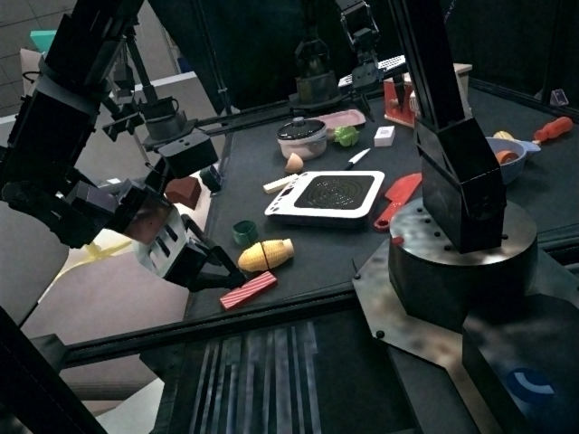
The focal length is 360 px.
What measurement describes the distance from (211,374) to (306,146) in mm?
545

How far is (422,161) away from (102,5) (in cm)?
28.4

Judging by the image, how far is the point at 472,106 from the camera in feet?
2.954

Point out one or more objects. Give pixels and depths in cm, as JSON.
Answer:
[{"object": "salmon slice", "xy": [228, 301], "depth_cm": 45.5}, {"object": "white block", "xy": [384, 136], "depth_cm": 79.6}, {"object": "lidded pot", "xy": [317, 143], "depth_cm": 78.5}, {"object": "white toy stove", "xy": [341, 210], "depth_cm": 54.1}, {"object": "yellow toy corn cob", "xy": [280, 252], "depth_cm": 49.4}, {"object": "dark green cylinder", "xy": [238, 235], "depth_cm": 56.9}]

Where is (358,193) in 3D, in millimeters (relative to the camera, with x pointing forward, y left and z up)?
(574, -112, 39)

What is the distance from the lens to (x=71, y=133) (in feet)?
0.792

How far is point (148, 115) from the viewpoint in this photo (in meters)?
1.146

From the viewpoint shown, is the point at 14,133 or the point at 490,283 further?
the point at 490,283

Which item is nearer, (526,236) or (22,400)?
(22,400)

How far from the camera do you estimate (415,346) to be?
317 mm

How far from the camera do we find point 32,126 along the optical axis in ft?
0.760

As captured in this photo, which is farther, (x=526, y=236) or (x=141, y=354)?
(x=141, y=354)

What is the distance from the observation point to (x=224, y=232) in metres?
0.624

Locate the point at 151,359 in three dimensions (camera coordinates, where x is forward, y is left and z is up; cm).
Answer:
(41.2, 15.9, -16.5)

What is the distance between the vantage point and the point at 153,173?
13.67 inches

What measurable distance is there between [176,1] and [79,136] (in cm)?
114.3

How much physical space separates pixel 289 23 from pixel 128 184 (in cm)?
112.5

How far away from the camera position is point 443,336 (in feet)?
1.048
